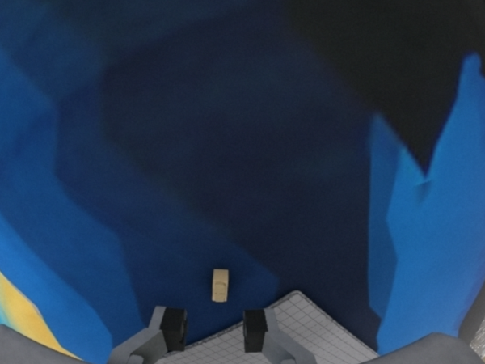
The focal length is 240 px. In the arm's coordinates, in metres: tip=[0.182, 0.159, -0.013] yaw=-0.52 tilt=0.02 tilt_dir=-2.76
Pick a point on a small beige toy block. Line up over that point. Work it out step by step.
Small beige toy block: at (217, 287)
Where the gripper would land: (216, 300)
Error right in the image ≈ 0.001 m
Error up in the image ≈ 0.012 m
Image right, in the arm's axes = (cos(yaw), sin(yaw)) = (cos(-0.52), sin(-0.52)) = (0.868, -0.497)
Image up, in the arm's axes = (-sin(yaw), cos(yaw)) = (0.497, 0.868)
Move = error right × image right + error up × image up = 0.001 × (0.868, -0.497) + 0.012 × (0.497, 0.868) = (0.007, 0.010) m
New position = tip + move = (0.182, 0.159) + (0.007, 0.010) = (0.189, 0.169) m
Distance to move = √(0.007² + 0.010²) = 0.012 m
Lined up already (within 0.02 m)? 0.012 < 0.02, so yes
